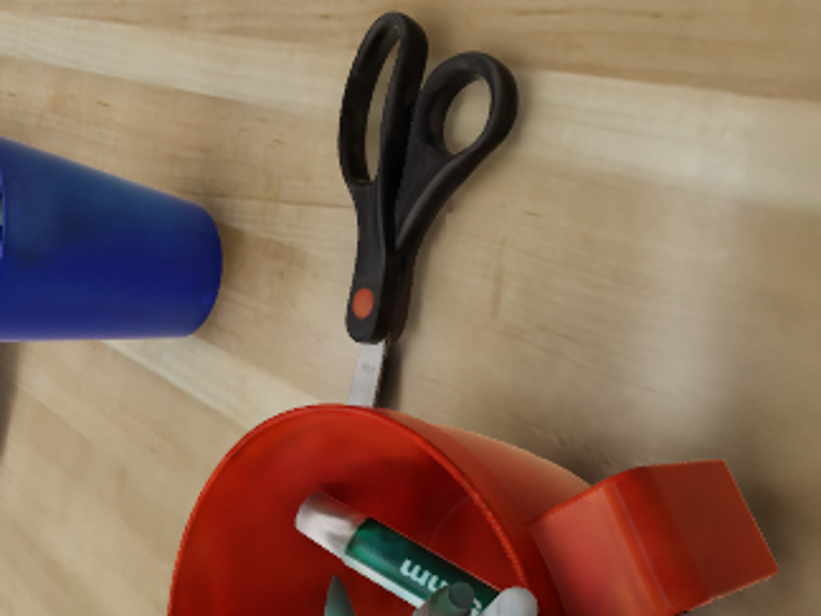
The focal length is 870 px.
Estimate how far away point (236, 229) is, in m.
0.375
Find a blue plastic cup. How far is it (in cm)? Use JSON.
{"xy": [138, 262], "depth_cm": 34.4}
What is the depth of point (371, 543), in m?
0.246
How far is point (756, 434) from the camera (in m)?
0.226
